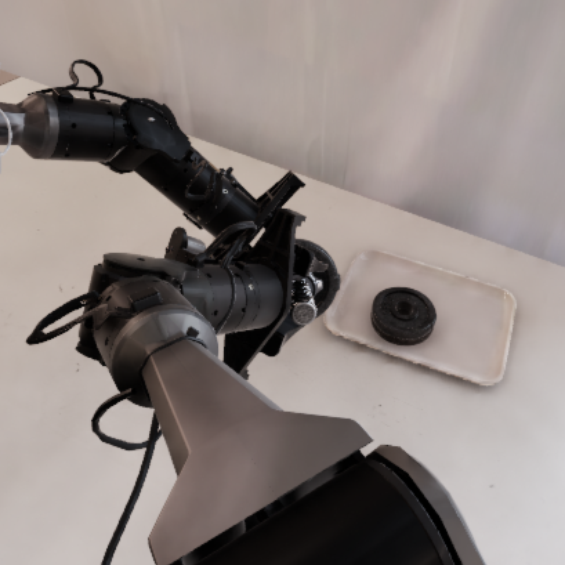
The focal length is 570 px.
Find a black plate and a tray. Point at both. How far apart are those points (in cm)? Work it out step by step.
Black plate: at (387, 301), depth ≈ 82.7 cm
Tray: at (471, 354), depth ≈ 80.1 cm
Gap in the image plane ≈ 13.6 cm
Depth gap = 82.7 − 80.1 = 2.6 cm
Total distance = √(gap in the image plane² + depth gap²) = √(13.6² + 2.6²) = 13.8 cm
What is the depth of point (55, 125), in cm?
47.9
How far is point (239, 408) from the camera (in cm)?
22.7
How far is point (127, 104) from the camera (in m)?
0.544
